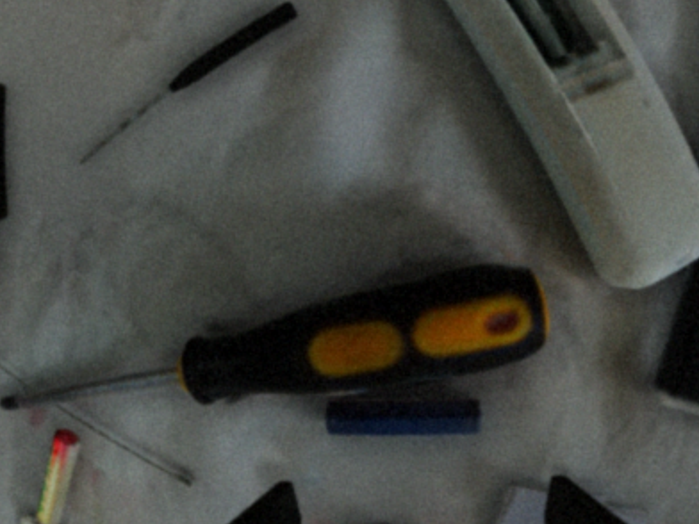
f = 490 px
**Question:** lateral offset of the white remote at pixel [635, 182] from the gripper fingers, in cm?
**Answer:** Right by 5.5 cm

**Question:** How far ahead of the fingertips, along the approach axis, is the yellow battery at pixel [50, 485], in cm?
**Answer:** Approximately 1.9 cm

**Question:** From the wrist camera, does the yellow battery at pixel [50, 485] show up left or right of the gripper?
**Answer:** Left

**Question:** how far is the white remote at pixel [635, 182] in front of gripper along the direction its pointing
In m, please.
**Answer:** Approximately 0.038 m

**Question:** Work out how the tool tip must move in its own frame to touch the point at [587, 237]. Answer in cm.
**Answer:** Right by 4.6 cm / up by 4.8 cm / forward by 4.7 cm

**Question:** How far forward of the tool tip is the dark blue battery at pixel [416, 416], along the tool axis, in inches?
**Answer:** Approximately 1.2 in

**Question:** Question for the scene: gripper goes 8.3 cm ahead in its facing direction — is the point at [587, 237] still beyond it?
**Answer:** No

